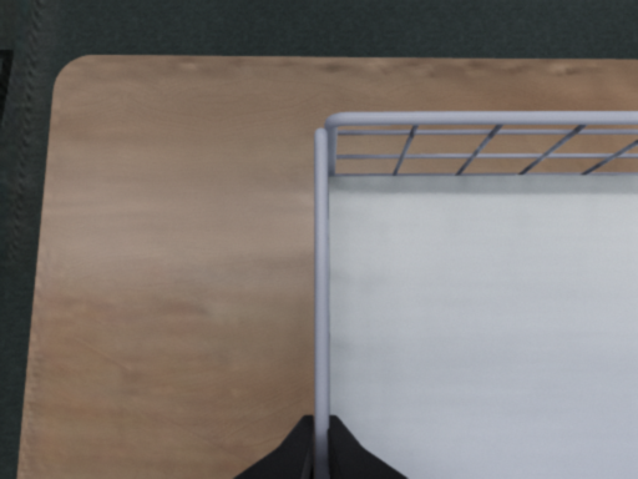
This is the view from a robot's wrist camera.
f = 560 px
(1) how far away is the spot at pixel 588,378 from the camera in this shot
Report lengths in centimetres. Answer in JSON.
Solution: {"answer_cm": 20}
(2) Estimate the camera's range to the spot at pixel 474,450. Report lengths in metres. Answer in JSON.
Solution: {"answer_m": 0.20}
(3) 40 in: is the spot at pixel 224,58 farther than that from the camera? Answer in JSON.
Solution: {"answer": false}
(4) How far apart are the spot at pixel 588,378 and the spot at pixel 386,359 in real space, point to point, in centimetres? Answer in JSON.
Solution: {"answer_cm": 7}
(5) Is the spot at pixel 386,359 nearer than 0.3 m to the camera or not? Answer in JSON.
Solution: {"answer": true}
